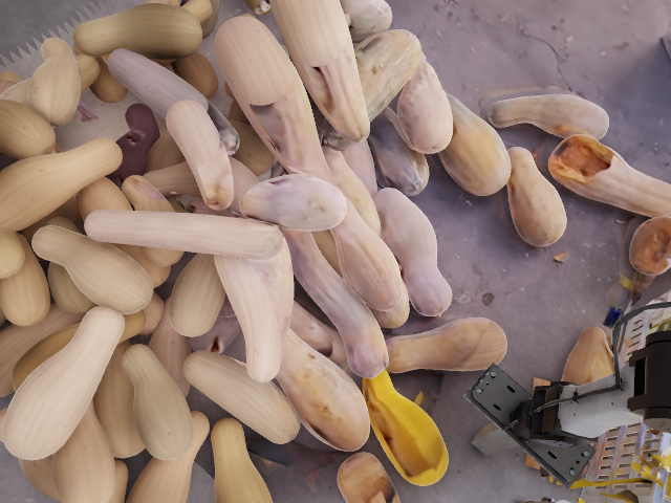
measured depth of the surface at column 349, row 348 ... 1.120 m.
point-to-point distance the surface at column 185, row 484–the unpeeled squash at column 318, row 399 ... 0.328 m.
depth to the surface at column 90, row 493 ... 0.981 m.
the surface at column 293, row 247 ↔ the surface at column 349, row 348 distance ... 0.254 m.
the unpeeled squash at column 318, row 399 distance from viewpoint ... 1.073 m.
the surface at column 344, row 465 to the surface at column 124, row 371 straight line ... 0.516 m.
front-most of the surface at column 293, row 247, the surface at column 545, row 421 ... The surface at column 545, row 421.
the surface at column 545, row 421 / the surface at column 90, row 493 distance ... 0.821 m.
